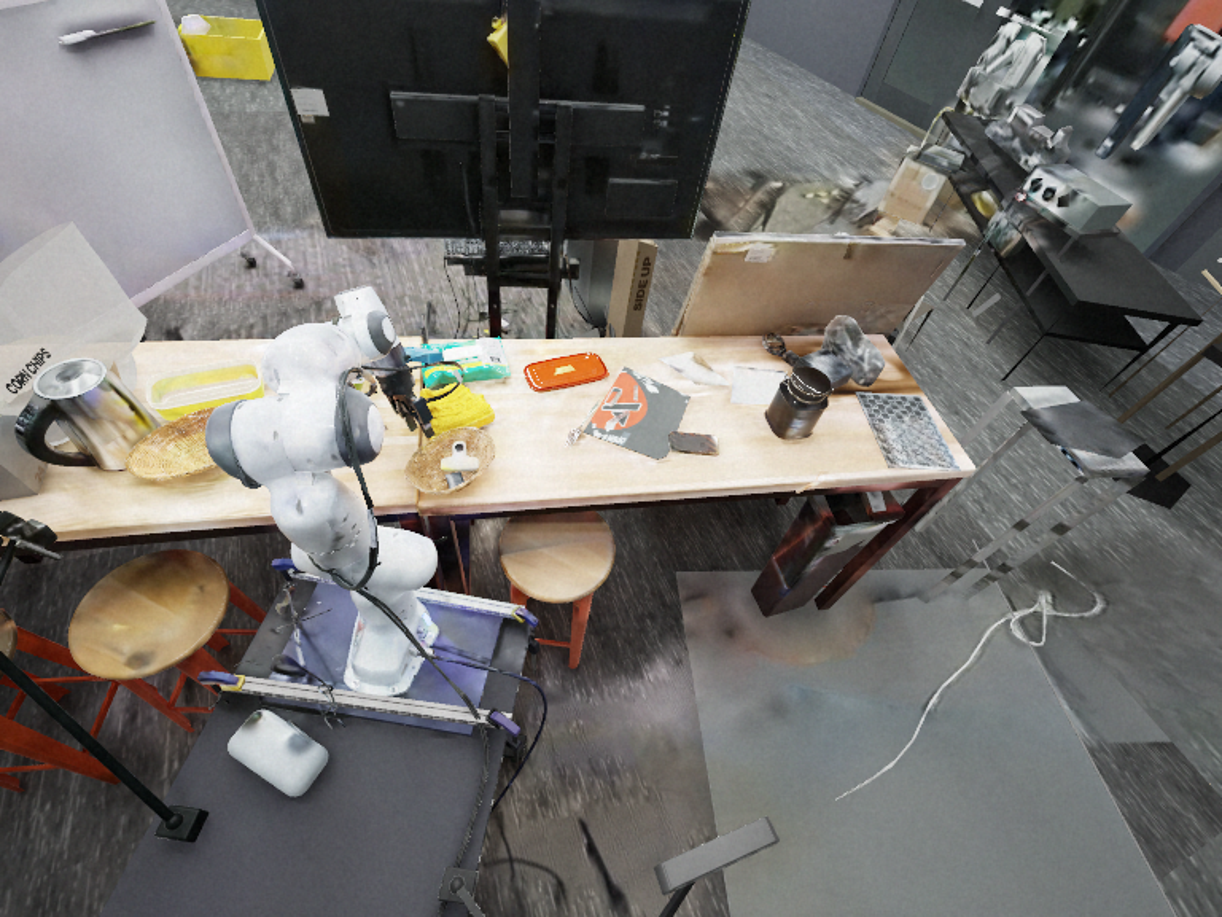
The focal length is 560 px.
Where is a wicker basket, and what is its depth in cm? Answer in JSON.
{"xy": [489, 452], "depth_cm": 137.4}
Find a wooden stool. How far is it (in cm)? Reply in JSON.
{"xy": [554, 573], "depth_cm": 156.0}
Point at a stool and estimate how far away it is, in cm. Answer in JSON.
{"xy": [153, 615], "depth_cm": 137.7}
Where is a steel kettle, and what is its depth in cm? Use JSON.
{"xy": [99, 403], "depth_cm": 114.0}
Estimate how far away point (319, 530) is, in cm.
76.9
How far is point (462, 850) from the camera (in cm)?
103.8
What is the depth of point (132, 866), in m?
0.99
